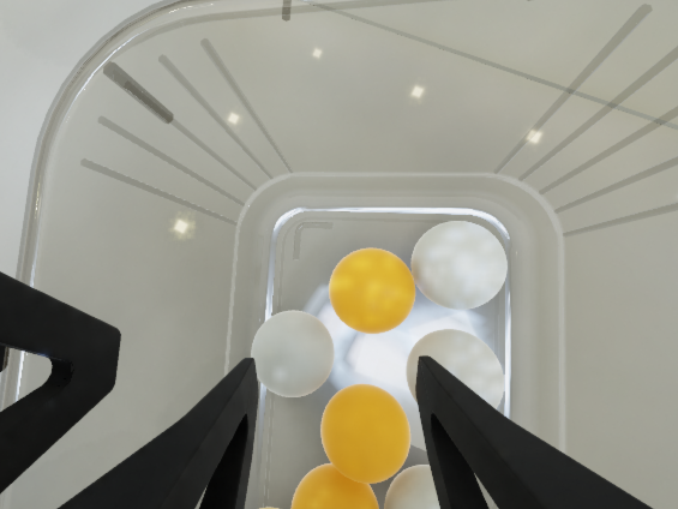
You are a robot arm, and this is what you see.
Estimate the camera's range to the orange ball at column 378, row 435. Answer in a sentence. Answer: Looking through the camera, the orange ball at column 378, row 435 is about 15.4 cm away.
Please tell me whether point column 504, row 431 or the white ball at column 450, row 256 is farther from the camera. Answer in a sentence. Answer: In this photo, of point column 504, row 431 and the white ball at column 450, row 256, the more distant one is the white ball at column 450, row 256.
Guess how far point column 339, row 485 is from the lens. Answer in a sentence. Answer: The estimated depth of point column 339, row 485 from the camera is 16.2 cm.
